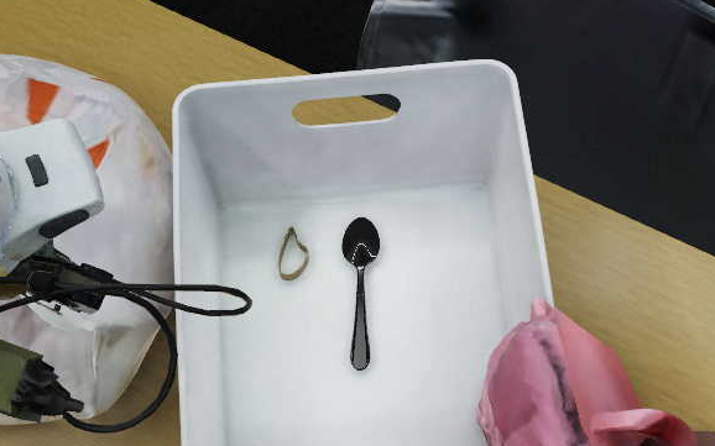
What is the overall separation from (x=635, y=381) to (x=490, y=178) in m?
0.224

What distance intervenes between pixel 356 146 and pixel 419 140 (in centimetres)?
5.6

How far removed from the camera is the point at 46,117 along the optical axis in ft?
4.103

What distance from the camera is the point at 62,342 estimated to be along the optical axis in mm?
1261

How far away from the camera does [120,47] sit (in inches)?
56.63

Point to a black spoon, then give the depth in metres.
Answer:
[359,253], 1.291 metres

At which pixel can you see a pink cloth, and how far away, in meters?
(541, 391), 1.042 meters

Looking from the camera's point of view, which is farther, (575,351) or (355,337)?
(355,337)

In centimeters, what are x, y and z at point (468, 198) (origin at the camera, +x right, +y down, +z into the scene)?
(10.2, -2.3, 132.5)

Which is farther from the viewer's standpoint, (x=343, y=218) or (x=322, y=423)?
(x=343, y=218)

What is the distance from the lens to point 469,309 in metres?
1.270

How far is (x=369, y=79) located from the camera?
120.9cm

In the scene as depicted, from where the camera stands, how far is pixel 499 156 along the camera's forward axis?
1.258 meters

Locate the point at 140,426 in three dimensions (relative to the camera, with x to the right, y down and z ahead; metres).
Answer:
(-0.186, 0.175, 1.239)

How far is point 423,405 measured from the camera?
1.229m

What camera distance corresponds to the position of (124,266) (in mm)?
1174

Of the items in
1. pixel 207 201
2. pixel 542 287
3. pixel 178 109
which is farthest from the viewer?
pixel 207 201

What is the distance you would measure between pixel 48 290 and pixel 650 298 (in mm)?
616

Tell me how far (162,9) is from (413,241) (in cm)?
37.1
